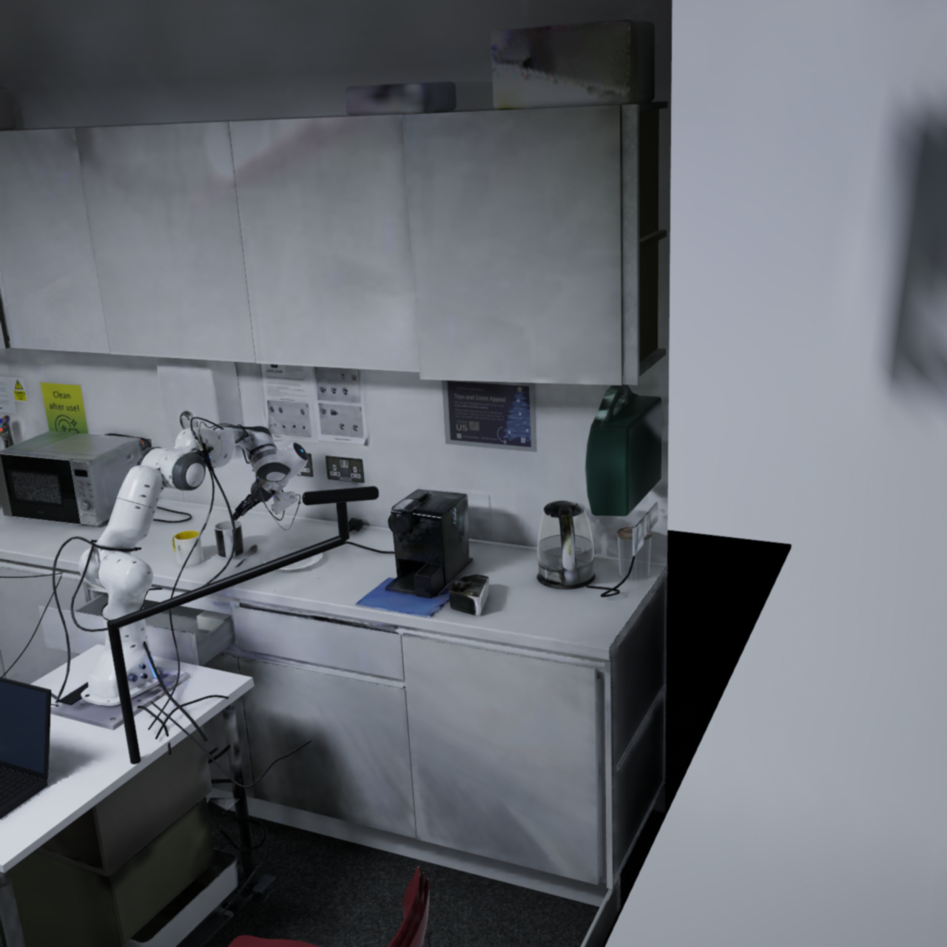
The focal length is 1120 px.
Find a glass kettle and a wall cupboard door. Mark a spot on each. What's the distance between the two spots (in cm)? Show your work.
Glass kettle: pixel (566, 525), depth ≈ 323.4 cm
Wall cupboard door: pixel (188, 201), depth ≈ 343.3 cm
Difference in the image plane ≈ 150.3 cm
Depth difference = 343.3 − 323.4 = 19.9 cm
Distance = √(difference in the image plane² + depth difference²) = √(150.3² + 19.9²) = 151.6 cm
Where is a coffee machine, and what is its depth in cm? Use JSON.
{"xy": [423, 565], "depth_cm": 347.5}
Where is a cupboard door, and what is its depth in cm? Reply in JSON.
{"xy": [496, 714], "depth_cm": 319.6}
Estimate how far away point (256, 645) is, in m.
3.502
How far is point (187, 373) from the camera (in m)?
3.839
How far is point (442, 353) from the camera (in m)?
3.159
